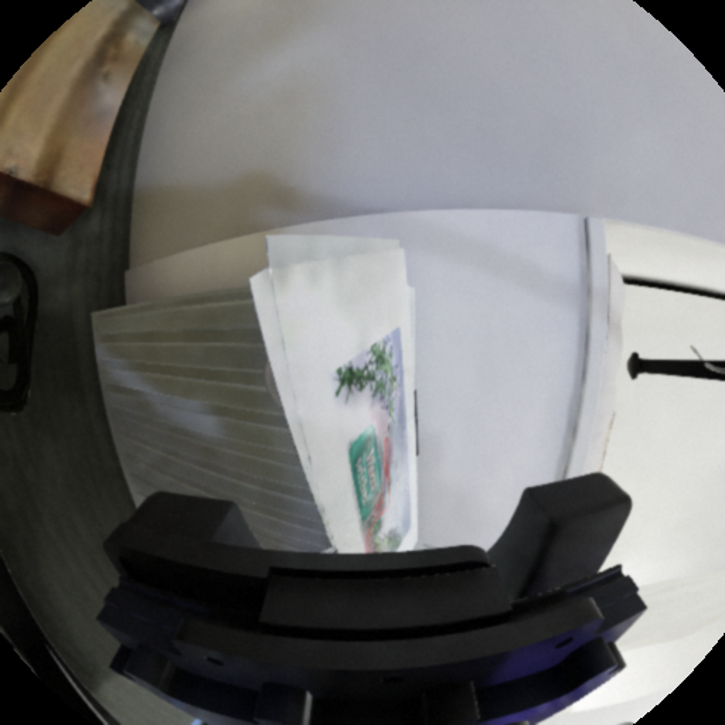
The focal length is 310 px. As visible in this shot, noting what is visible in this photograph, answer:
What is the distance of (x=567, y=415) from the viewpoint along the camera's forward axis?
273mm

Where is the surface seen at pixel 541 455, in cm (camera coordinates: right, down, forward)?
(19.4, 10.1, 29.0)

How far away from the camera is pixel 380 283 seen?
0.181m

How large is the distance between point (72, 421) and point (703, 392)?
1481 millimetres

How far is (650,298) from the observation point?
534mm

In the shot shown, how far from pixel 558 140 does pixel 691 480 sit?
1.069 metres

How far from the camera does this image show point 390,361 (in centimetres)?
20.0

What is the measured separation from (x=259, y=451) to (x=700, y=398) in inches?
42.38

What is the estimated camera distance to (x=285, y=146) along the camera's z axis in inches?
12.91

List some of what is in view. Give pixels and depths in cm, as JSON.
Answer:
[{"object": "white picture card", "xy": [336, 303], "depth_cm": 14.6}]

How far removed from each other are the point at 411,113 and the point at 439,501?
0.455 meters

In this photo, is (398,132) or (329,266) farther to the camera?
(398,132)

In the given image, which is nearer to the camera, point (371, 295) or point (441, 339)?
point (371, 295)

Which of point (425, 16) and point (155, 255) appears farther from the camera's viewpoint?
point (155, 255)

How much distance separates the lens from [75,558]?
1.055 feet

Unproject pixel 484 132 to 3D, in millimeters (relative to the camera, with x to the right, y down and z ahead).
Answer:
(131, -246, 252)

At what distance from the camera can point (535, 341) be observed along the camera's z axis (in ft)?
0.896

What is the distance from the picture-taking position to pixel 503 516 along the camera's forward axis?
31.6 cm
